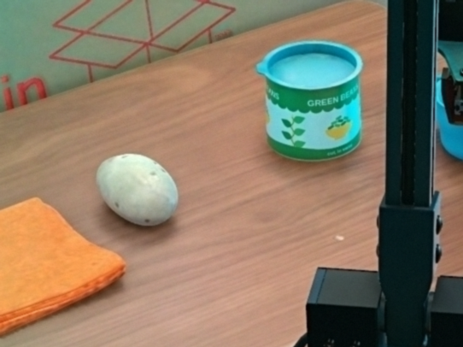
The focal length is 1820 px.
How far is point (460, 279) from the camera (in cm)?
83.6
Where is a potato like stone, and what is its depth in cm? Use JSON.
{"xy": [148, 205], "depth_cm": 110.0}
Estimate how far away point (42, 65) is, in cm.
126.4
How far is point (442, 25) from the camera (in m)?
1.09
